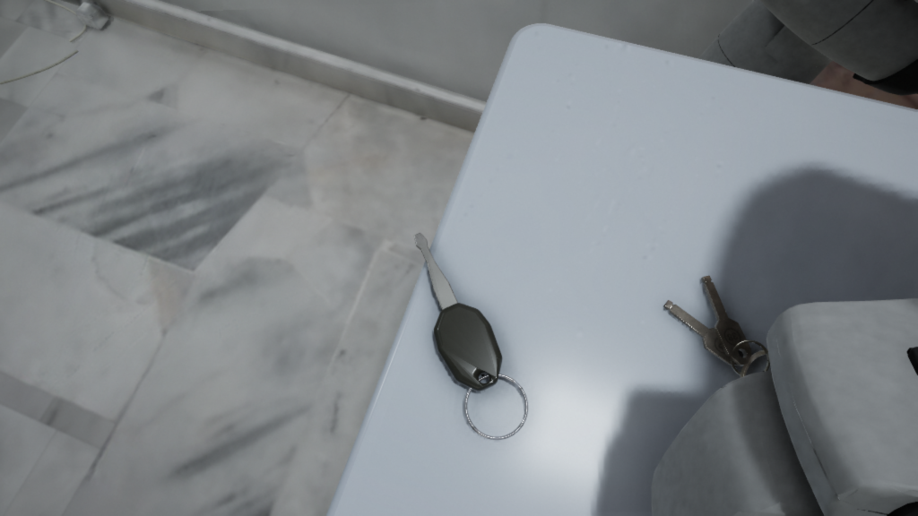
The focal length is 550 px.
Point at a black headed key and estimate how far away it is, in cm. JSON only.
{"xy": [457, 345], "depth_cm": 27.7}
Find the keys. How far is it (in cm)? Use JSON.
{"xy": [733, 339], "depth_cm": 28.2}
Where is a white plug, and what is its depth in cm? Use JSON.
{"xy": [84, 12], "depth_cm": 130.3}
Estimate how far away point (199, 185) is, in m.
1.17
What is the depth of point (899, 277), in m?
0.29
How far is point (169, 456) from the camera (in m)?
0.97
